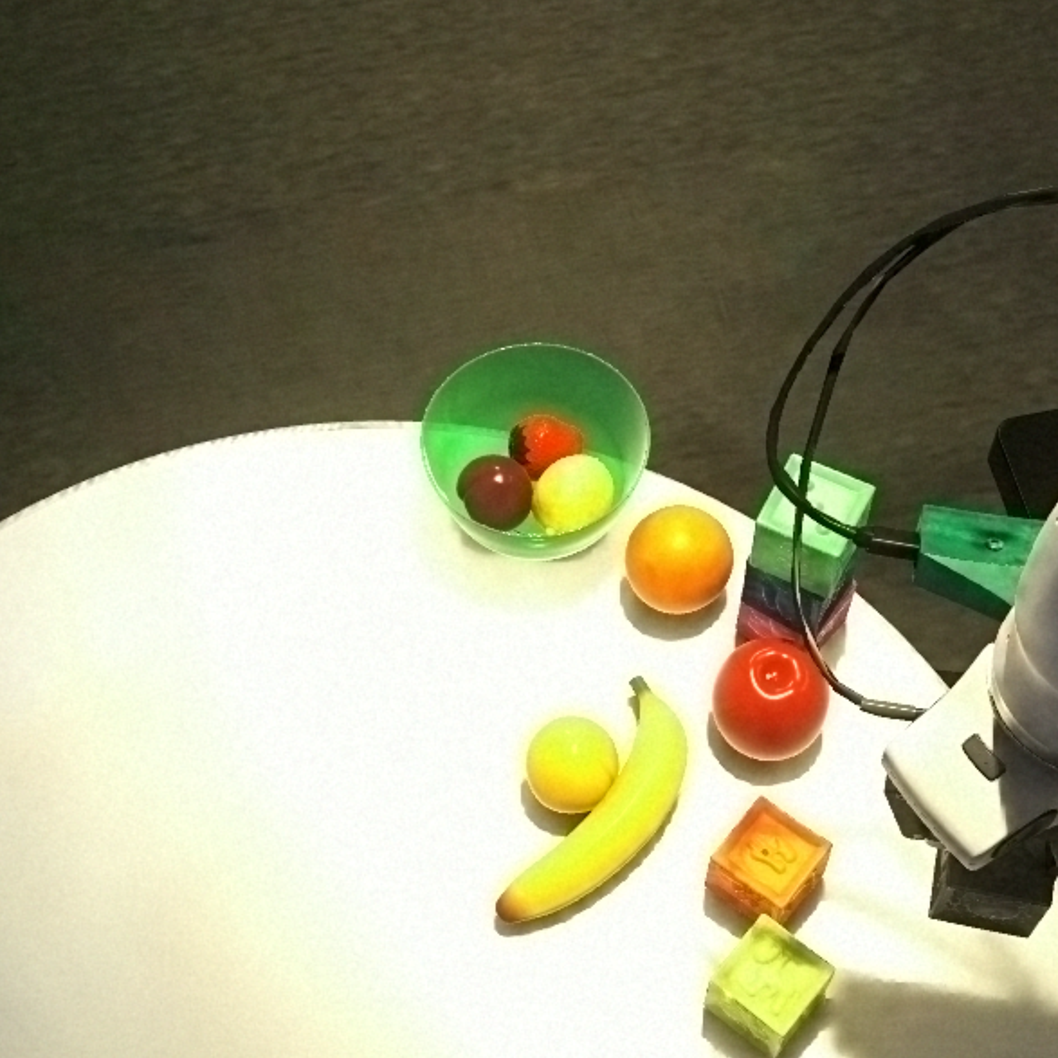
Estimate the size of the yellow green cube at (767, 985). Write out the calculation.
True span ≈ 6.2 cm
Endpoints: (728, 954), (807, 1016)
Span in pixels = √((807 − 728)² + (1016 − 954)²) = 100 px
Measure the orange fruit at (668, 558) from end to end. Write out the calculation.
True span ≈ 7.1 cm
Endpoints: (624, 558), (733, 558)
Span in pixels = 733 − 624 = 109 px
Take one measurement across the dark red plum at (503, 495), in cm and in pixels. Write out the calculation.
True span ≈ 5.4 cm
Endpoints: (459, 473), (531, 509)
Span in pixels = √((531 − 459)² + (509 − 473)²) = 80 px
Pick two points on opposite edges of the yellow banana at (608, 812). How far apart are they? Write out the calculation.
True span ≈ 15.4 cm
Endpoints: (547, 913), (672, 709)
Span in pixels = √((672 − 547)² + (913 − 709)²) = 239 px
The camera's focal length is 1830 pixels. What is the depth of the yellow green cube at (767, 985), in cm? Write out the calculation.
Distance = focal length × true span / span in pixels = 1830 × 6.2 / 100 = 113.5 cm
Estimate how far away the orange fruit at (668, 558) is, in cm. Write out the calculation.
Distance = focal length × true span / span in pixels = 1830 × 7.1 / 109 = 119.2 cm
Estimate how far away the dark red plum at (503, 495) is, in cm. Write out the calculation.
Distance = focal length × true span / span in pixels = 1830 × 5.4 / 80 = 123.5 cm
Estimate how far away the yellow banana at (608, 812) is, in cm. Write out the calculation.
Distance = focal length × true span / span in pixels = 1830 × 15.4 / 239 = 117.9 cm
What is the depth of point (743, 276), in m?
2.67
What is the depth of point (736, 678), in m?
1.13
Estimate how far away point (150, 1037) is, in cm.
111.3
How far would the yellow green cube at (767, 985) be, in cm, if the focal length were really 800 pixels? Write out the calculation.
Distance = focal length × true span / span in pixels = 800 × 6.2 / 100 = 49.6 cm
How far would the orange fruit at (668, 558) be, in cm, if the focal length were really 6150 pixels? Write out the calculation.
Distance = focal length × true span / span in pixels = 6150 × 7.1 / 109 = 400.6 cm
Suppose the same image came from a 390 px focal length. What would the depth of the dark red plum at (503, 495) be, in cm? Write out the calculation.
Distance = focal length × true span / span in pixels = 390 × 5.4 / 80 = 26.3 cm
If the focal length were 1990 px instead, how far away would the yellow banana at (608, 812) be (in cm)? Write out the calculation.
Distance = focal length × true span / span in pixels = 1990 × 15.4 / 239 = 128.2 cm
